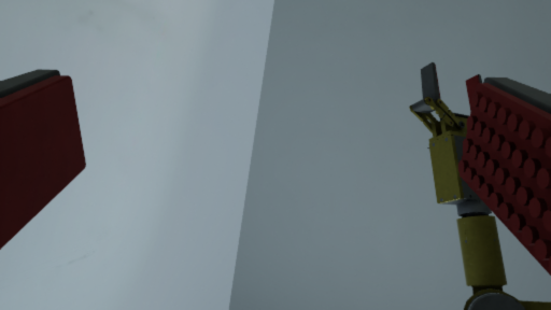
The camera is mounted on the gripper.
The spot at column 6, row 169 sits 6.9 centimetres from the camera.
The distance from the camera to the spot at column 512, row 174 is 7.5 centimetres.
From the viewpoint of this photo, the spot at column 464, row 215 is 59.4 centimetres away.
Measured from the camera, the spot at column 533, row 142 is 6.7 centimetres away.
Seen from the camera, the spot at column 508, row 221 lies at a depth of 7.6 centimetres.
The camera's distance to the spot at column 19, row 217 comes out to 7.3 centimetres.
